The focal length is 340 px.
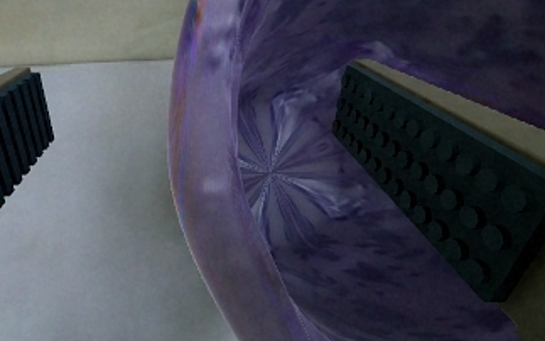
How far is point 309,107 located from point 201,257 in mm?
346

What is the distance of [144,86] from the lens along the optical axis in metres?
0.363

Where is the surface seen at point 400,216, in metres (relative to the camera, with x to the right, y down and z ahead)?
(0.103, 0.041, 0.357)

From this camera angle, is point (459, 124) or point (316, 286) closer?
point (459, 124)

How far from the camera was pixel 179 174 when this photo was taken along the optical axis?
89 mm

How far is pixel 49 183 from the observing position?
0.316 m

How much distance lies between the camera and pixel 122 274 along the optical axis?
0.340 m

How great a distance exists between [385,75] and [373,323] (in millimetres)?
194

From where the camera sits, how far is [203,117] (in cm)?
8.7

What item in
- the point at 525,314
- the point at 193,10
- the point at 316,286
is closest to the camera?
the point at 525,314

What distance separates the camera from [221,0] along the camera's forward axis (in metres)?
0.093

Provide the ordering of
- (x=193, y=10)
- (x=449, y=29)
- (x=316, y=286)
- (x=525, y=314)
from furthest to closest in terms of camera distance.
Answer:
(x=316, y=286) → (x=449, y=29) → (x=193, y=10) → (x=525, y=314)

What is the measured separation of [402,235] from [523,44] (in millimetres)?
165

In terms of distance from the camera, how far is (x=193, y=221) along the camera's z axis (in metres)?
0.088

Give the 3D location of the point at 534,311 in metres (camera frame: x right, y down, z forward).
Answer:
(0.029, 0.017, 0.053)

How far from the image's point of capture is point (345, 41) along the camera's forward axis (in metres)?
0.290

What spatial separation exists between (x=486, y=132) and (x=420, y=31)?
0.799ft

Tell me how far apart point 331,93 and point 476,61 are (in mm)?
135

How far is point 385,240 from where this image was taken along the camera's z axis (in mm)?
352

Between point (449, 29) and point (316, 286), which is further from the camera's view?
point (316, 286)

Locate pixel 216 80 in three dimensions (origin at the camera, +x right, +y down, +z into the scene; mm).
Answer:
(-17, -25, 90)

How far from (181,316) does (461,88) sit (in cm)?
32.8
